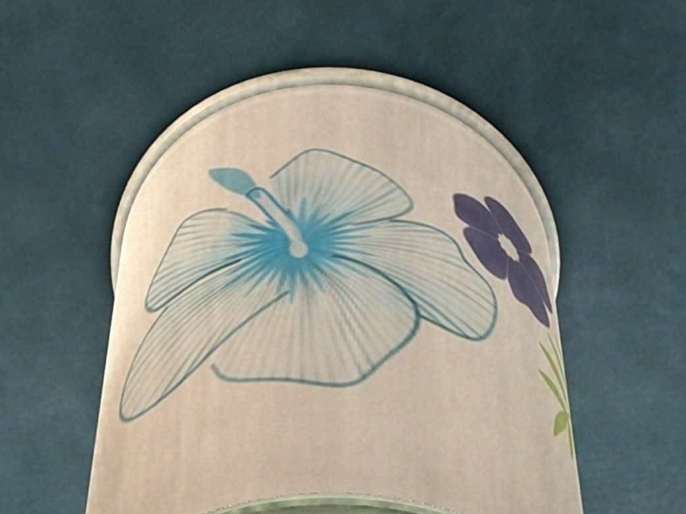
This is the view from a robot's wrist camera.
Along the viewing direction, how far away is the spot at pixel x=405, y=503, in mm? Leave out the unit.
87

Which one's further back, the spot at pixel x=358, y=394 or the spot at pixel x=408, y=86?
spot at pixel x=408, y=86

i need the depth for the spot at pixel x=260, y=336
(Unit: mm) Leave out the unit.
105

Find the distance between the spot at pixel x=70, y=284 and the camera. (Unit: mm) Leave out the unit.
171

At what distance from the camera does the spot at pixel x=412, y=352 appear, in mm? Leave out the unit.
104

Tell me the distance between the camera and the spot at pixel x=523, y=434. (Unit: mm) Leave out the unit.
103

